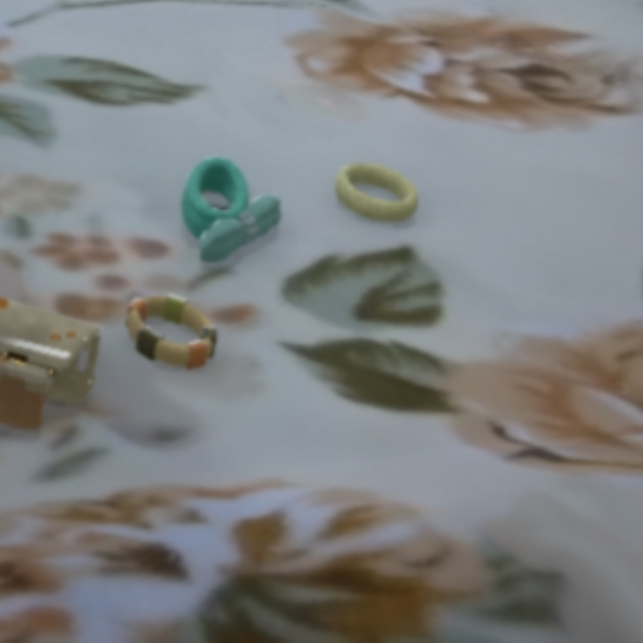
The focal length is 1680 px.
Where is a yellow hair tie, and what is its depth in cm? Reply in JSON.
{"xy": [347, 178], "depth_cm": 62.8}
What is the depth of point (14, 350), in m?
0.485
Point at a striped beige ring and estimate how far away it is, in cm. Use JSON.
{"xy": [172, 308], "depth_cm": 54.0}
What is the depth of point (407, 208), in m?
0.617
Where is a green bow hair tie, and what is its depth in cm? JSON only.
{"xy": [233, 233], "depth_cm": 57.7}
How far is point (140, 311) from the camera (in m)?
0.533
